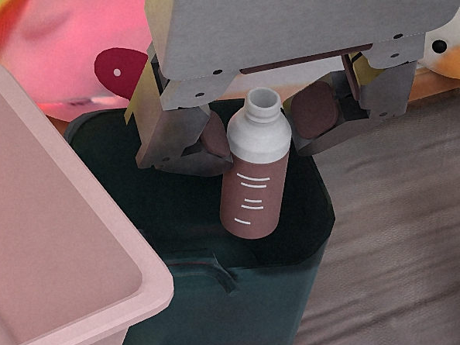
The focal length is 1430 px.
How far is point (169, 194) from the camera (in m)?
1.01
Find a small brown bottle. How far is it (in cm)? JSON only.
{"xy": [259, 186], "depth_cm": 86.4}
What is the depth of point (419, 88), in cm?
113.3
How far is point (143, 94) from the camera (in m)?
0.78
